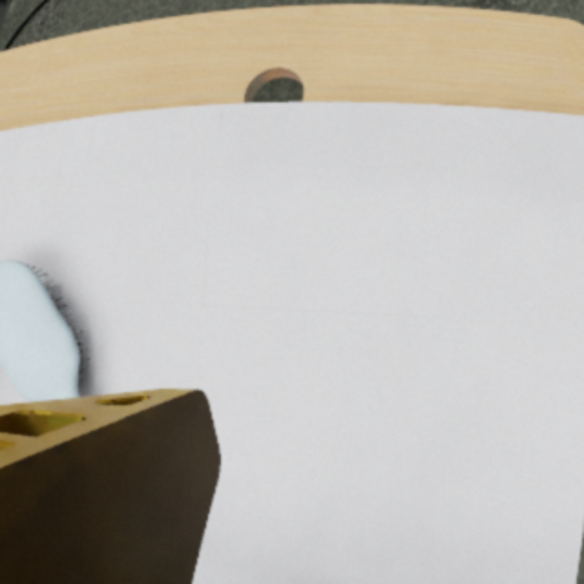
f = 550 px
1. Let me know whether the light blue hairbrush near [39, 347] is farther from the camera than 600 millimetres.
No
2. Can you tell if the spot at pixel [194, 223] is closer to the camera than the spot at pixel [451, 376]?
No
3. am i right that the spot at pixel [406, 435] is further from camera than the spot at pixel [117, 123]
No
